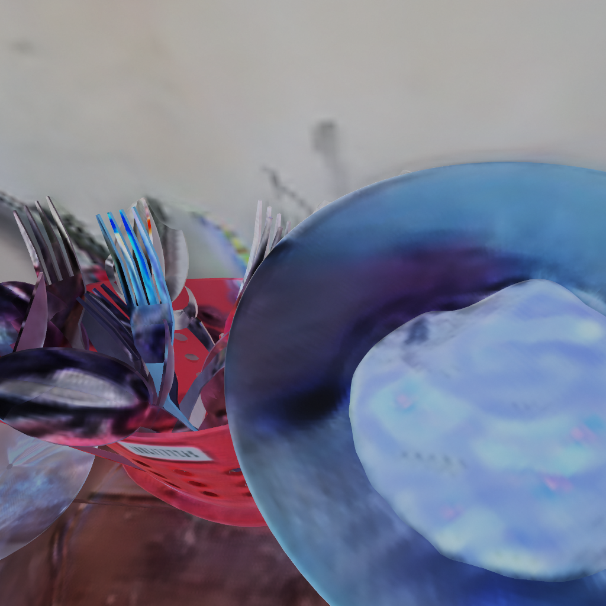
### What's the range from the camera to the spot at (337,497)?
About 10.7 centimetres

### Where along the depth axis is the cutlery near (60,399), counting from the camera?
About 17.0 centimetres

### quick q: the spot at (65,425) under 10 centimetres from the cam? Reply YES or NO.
NO

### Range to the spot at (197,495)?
About 24.4 centimetres

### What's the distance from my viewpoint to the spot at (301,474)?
About 10.9 centimetres

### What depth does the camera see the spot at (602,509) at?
About 10.2 centimetres

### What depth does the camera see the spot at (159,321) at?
About 18.6 centimetres

